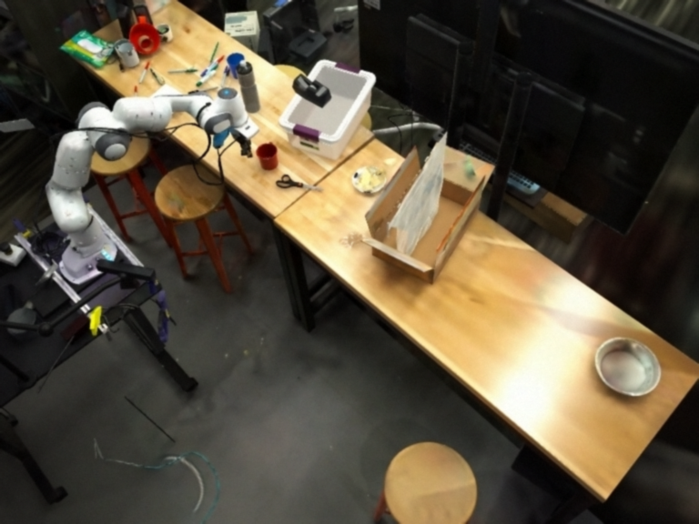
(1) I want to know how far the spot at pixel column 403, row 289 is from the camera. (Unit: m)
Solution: 2.40 meters
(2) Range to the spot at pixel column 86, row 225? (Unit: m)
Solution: 2.25 meters
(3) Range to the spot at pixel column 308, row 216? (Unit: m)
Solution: 2.59 meters
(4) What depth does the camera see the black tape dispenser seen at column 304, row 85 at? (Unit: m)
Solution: 2.67 meters
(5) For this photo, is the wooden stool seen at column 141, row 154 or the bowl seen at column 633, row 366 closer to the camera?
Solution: The bowl
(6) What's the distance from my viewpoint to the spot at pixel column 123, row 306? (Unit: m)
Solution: 2.47 meters
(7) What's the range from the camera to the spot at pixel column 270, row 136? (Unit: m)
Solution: 2.82 meters
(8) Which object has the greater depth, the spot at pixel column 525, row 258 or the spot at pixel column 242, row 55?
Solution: The spot at pixel column 242, row 55
